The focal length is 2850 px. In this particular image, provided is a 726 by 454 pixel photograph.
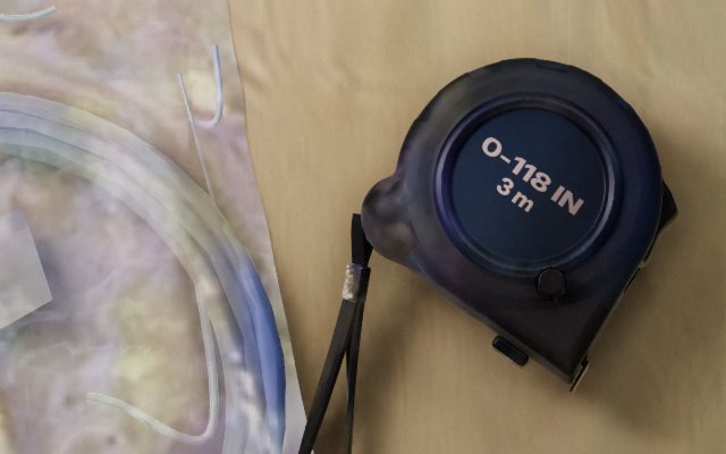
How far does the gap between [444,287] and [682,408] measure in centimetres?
6.5

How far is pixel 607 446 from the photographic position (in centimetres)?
65.5

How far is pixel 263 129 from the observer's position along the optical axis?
0.675 m

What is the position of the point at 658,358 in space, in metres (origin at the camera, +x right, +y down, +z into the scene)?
(0.068, 0.030, 0.660)

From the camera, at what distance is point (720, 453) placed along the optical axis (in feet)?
2.147

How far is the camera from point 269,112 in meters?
0.676

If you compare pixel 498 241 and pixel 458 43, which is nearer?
pixel 498 241

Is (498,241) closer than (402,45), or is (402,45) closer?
(498,241)

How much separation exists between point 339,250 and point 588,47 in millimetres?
77

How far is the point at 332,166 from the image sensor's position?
0.672 metres

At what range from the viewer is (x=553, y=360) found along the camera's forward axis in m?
0.632

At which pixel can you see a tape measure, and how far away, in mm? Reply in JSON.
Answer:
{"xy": [516, 212], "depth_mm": 635}

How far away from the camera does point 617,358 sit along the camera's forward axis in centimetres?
66.0

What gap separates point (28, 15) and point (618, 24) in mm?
140

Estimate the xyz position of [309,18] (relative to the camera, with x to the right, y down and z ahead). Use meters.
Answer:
(-0.013, -0.050, 0.681)

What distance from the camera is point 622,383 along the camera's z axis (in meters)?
0.659

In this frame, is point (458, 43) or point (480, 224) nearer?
point (480, 224)
